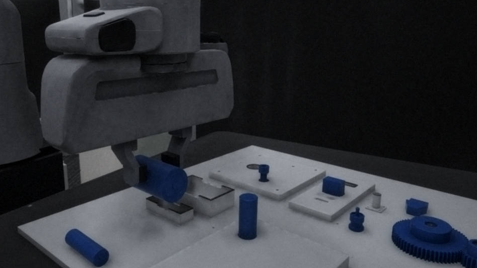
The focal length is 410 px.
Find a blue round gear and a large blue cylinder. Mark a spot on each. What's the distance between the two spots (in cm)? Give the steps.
Blue round gear: at (415, 235), depth ≈ 36.3 cm
Large blue cylinder: at (161, 185), depth ≈ 36.7 cm
Gap in the image plane ≈ 23.2 cm
Depth gap = 36.7 - 36.3 = 0.4 cm
Distance = √(gap in the image plane² + depth gap²) = √(23.2² + 0.4²) = 23.2 cm
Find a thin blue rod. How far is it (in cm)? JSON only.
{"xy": [92, 256], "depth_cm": 33.0}
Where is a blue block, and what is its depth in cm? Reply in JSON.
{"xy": [418, 207], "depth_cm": 42.6}
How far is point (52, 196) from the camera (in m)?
0.48
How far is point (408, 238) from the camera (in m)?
0.36
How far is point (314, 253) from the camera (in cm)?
33.1
